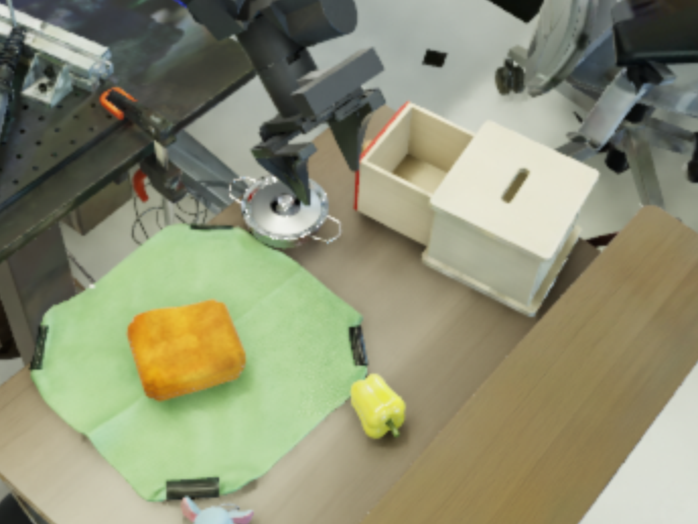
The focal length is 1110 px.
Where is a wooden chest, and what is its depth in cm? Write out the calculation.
Position in the image: (504, 244)
Opposite edges: (433, 267), (503, 128)
Size in pixels = sqrt((503 - 433)^2 + (267 - 128)^2) = 156 px
Physical size ≈ 18.2 cm
Distance = focal length * physical size / size in pixels = 1110 * 18.2 / 156 = 129.5 cm
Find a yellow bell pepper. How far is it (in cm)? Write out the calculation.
Position in the image: (376, 419)
Opposite edges: (366, 378), (390, 430)
Size in pixels = sqrt((390 - 366)^2 + (430 - 378)^2) = 57 px
Physical size ≈ 5.9 cm
Distance = focal length * physical size / size in pixels = 1110 * 5.9 / 57 = 114.9 cm
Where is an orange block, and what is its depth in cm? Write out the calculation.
Position in the image: (189, 366)
Opposite edges: (136, 362), (236, 331)
Size in pixels = sqrt((236 - 136)^2 + (362 - 331)^2) = 105 px
Physical size ≈ 10.3 cm
Distance = focal length * physical size / size in pixels = 1110 * 10.3 / 105 = 108.9 cm
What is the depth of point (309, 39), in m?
1.08
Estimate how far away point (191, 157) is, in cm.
217.2
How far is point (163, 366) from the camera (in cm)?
110.9
